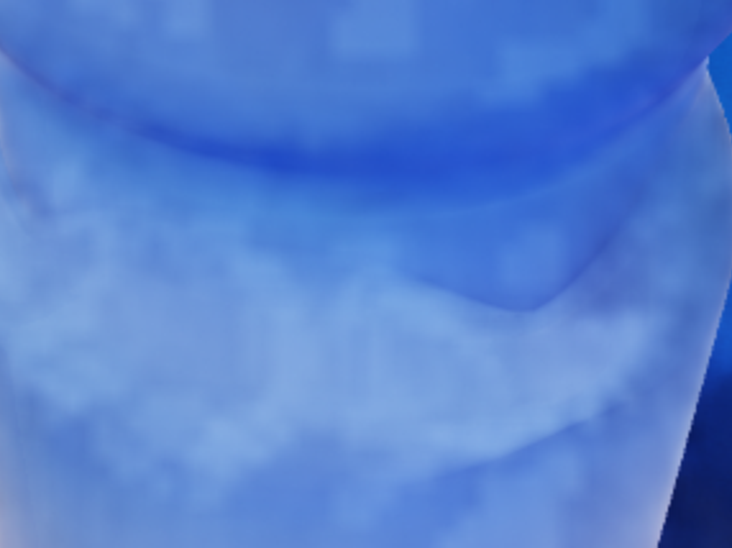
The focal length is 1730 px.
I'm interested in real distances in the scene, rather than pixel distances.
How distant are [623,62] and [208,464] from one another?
0.152 ft

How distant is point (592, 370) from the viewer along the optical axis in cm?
14.0

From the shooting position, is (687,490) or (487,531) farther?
(687,490)

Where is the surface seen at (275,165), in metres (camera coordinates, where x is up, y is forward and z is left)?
(0.008, 0.122, 0.006)

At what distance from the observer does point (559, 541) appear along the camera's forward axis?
0.497ft

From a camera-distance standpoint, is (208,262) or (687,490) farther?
(687,490)

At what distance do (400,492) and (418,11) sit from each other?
4.4 cm

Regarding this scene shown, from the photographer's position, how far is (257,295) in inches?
5.17

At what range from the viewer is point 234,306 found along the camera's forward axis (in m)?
0.132

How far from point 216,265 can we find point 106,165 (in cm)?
1.1

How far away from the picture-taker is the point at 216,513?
5.57 inches

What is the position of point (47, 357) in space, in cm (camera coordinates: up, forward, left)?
(-0.7, 14.0, 2.6)

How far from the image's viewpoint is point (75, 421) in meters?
0.142

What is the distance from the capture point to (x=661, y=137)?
0.137m

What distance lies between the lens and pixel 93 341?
5.39 inches

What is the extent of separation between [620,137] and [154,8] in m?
0.038

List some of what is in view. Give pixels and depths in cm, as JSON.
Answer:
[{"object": "blue water bottle", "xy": [280, 513], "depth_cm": 14.0}]
